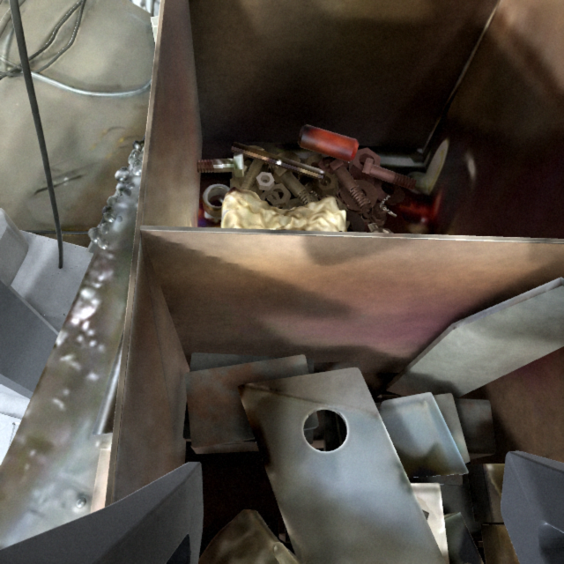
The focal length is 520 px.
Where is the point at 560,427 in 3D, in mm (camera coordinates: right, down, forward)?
(106, 55, 196)

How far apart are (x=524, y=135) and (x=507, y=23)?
0.06 m

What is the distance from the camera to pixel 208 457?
10.36 inches

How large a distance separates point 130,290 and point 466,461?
6.54 inches

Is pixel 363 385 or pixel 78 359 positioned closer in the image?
pixel 363 385

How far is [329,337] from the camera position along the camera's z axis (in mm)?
228

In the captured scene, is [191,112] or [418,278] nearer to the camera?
[418,278]

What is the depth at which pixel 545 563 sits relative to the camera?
8.8cm

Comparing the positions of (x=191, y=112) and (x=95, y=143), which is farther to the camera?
(x=95, y=143)

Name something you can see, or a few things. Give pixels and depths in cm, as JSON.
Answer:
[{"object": "metal plate", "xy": [367, 519], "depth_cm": 19.1}]

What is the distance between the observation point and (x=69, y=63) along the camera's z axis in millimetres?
1544

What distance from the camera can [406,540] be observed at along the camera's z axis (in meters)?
0.19

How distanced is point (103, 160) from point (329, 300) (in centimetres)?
137.0

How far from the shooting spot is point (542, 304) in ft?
0.52

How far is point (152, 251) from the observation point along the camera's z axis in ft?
0.50

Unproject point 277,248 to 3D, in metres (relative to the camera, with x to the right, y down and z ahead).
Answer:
(-0.001, -0.010, 0.150)

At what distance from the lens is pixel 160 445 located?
181mm

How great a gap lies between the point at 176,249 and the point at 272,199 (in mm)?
164
